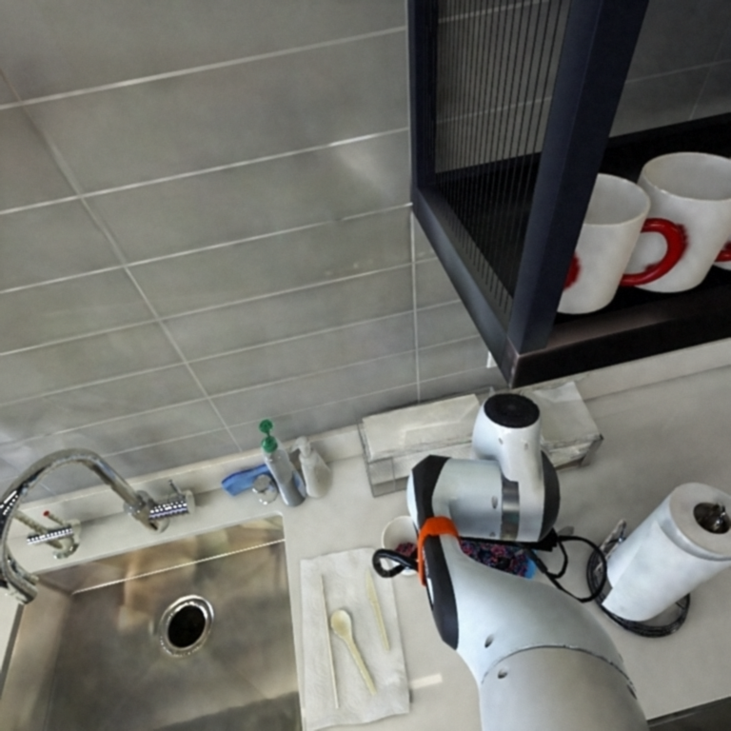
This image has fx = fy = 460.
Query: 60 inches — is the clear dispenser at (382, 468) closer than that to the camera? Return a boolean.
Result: true
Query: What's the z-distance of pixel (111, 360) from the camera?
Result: 29 inches
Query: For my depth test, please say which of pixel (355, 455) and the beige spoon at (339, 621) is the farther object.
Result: pixel (355, 455)
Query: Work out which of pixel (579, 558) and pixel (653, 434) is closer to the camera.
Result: pixel (579, 558)
